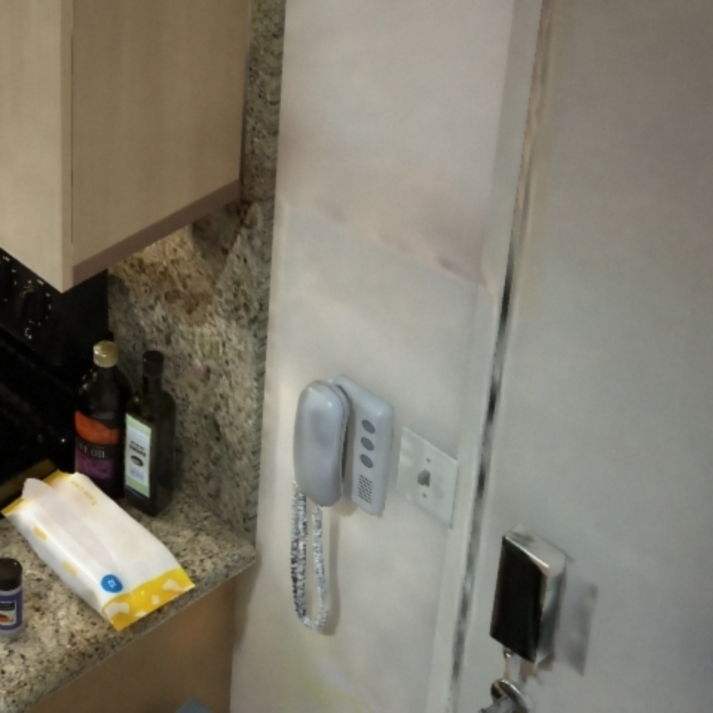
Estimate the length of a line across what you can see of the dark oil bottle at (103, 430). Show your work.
True size ≈ 7.1 cm
Opposite edges: (75, 428), (124, 433)
Apparent size = √((124 - 75)² + (433 - 428)²) = 49 px
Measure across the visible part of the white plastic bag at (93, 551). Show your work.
True size ≈ 13.6 cm
Opposite edges: (65, 584), (127, 514)
Apparent size = √((127 - 65)² + (584 - 514)²) = 94 px
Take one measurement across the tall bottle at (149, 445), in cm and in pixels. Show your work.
True size ≈ 7.1 cm
Opposite edges: (124, 444), (174, 446)
Apparent size = √((174 - 124)² + (446 - 444)²) = 50 px
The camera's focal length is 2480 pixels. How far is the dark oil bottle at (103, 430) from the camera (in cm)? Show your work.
Distance from the camera = focal length × true size / apparent size = 2480 × 7.1 / 49 = 359.3 cm
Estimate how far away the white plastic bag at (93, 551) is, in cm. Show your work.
Distance from the camera = focal length × true size / apparent size = 2480 × 13.6 / 94 = 358.8 cm
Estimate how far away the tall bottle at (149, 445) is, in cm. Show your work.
Distance from the camera = focal length × true size / apparent size = 2480 × 7.1 / 50 = 352.2 cm
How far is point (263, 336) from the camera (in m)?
3.278
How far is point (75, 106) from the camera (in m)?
2.845
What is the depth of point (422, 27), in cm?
280.3
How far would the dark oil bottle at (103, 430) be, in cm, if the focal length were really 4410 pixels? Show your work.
Distance from the camera = focal length × true size / apparent size = 4410 × 7.1 / 49 = 639.0 cm
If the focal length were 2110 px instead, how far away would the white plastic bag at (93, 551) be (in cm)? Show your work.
Distance from the camera = focal length × true size / apparent size = 2110 × 13.6 / 94 = 305.3 cm
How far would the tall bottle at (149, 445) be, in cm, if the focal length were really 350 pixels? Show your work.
Distance from the camera = focal length × true size / apparent size = 350 × 7.1 / 50 = 49.7 cm
